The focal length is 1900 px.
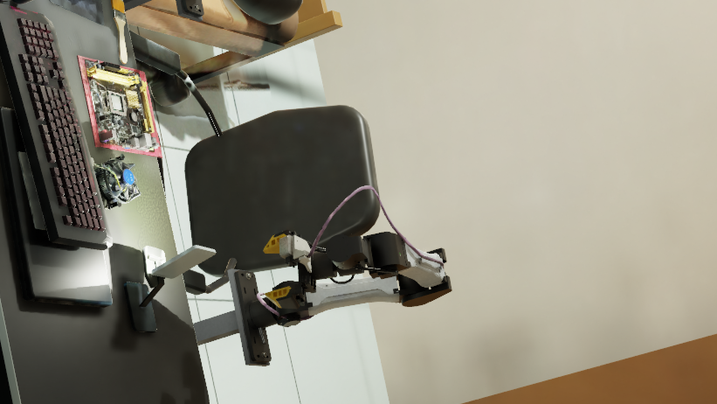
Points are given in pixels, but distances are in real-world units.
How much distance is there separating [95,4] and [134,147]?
1.029ft

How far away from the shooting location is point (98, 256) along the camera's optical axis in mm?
3626

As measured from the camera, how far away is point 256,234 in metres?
4.47

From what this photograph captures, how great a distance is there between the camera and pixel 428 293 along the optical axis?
155.94 inches

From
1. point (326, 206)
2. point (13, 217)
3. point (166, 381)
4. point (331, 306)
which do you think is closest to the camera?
point (13, 217)

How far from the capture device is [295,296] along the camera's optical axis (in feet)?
12.38

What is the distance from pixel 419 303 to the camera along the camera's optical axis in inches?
158.25

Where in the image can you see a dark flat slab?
(41, 279)

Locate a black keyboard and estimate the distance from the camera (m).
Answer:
[74,184], 3.556 m

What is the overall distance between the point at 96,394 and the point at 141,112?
685 mm

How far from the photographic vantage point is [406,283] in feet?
13.09

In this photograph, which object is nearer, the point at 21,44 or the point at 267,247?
the point at 21,44

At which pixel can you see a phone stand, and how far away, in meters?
[137,294], 3.734 meters

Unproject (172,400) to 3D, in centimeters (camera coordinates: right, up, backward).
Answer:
(-36.8, -39.1, -374.8)

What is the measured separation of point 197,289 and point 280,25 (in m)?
1.40

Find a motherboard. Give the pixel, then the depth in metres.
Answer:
(113, 121), 3.838 metres

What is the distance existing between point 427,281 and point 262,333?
385mm

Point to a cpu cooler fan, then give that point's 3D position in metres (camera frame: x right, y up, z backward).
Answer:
(116, 172), at (-0.475, 0.058, -3.724)

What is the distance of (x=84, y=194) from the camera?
356.0cm

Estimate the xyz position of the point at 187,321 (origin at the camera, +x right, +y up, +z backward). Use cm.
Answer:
(-35.0, -24.4, -387.9)

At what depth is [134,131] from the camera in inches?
153.50

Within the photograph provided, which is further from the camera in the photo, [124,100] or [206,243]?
[206,243]
